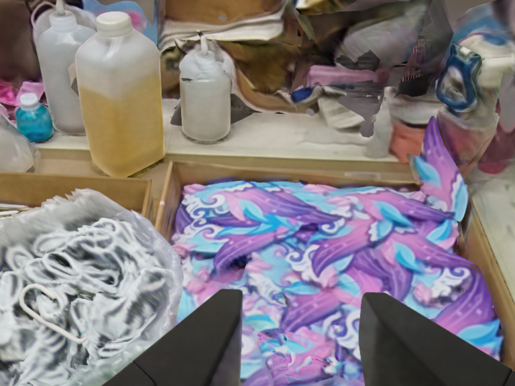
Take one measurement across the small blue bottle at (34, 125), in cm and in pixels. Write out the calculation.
Real size ≈ 5.2 cm
Edges: (32, 107), (37, 142)
Apparent size = √((37 − 32)² + (142 − 107)²) = 35 px
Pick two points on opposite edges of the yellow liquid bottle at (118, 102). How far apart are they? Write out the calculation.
Real size ≈ 10.2 cm
Edges: (80, 105), (161, 100)
Apparent size = √((161 − 80)² + (105 − 100)²) = 81 px
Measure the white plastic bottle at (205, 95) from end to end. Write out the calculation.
Real size ≈ 10.9 cm
Edges: (205, 69), (205, 141)
Apparent size = 141 − 69 = 72 px
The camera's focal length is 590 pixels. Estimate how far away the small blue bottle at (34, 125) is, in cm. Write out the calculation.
Depth = focal length × real size / apparent size = 590 × 5.2 / 35 = 87.7 cm
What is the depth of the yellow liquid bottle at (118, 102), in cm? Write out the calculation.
Depth = focal length × real size / apparent size = 590 × 10.2 / 81 = 74.3 cm
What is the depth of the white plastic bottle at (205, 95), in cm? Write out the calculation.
Depth = focal length × real size / apparent size = 590 × 10.9 / 72 = 89.3 cm
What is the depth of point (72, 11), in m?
0.85
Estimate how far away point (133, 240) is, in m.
0.48
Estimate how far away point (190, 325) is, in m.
0.09
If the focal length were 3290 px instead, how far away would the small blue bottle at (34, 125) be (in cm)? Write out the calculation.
Depth = focal length × real size / apparent size = 3290 × 5.2 / 35 = 488.8 cm
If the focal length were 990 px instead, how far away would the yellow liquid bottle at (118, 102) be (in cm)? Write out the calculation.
Depth = focal length × real size / apparent size = 990 × 10.2 / 81 = 124.7 cm
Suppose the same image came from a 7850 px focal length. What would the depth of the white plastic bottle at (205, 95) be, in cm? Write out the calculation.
Depth = focal length × real size / apparent size = 7850 × 10.9 / 72 = 1188.4 cm
